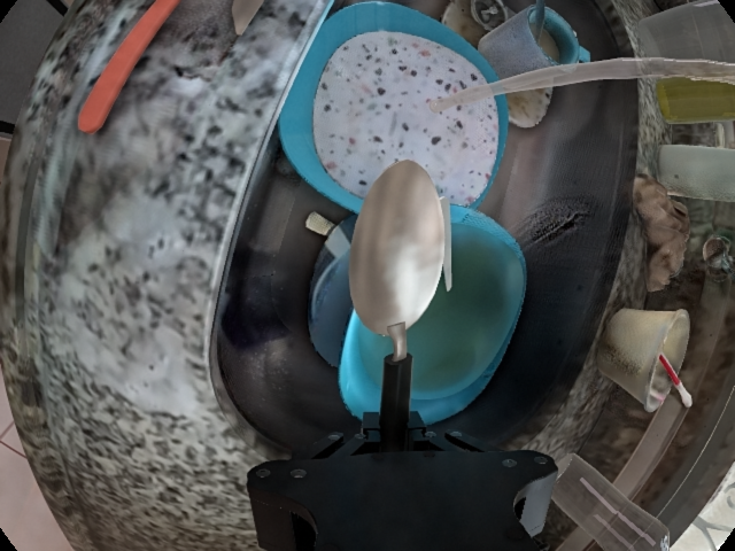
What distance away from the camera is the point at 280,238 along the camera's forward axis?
0.917ft

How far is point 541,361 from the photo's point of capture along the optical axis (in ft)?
0.951

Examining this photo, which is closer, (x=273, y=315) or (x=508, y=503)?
(x=508, y=503)

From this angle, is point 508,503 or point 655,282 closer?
point 508,503

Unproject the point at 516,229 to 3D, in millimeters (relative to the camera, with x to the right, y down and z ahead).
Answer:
(187, -59, 353)

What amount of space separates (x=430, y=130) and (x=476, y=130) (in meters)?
0.051

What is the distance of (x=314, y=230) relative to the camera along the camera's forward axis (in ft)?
0.915

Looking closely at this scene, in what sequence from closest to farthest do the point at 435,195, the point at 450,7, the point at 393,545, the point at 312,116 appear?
the point at 393,545, the point at 435,195, the point at 312,116, the point at 450,7

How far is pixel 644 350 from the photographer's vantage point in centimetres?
18.5

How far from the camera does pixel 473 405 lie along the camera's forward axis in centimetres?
32.4

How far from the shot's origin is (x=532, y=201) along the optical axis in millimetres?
345

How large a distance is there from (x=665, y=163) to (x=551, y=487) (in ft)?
1.246

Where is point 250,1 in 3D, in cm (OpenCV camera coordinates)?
(-5.8, -13.6, 10.1)

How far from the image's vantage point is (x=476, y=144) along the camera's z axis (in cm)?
27.6

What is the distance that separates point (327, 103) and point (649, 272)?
392 millimetres

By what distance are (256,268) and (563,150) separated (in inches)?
15.19

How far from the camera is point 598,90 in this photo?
25.8cm
